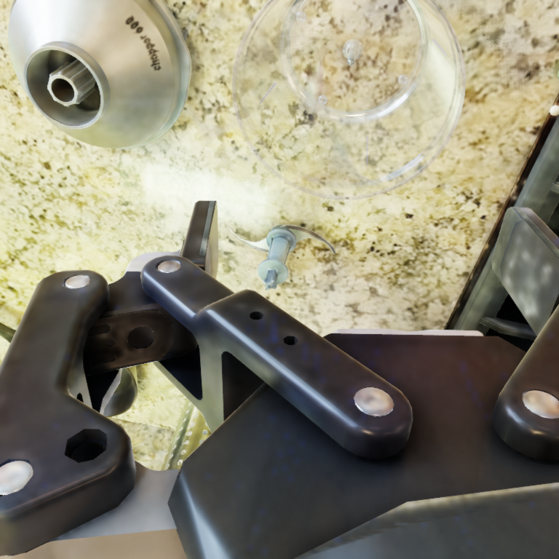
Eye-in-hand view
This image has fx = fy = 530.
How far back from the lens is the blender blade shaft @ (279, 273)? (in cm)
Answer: 46.1
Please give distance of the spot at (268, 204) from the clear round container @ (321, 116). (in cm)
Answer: 10.3
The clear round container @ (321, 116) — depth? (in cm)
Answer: 41.5
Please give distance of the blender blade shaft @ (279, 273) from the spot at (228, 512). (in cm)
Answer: 39.3
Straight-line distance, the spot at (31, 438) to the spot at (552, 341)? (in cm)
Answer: 8.4
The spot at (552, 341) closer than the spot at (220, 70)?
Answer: Yes
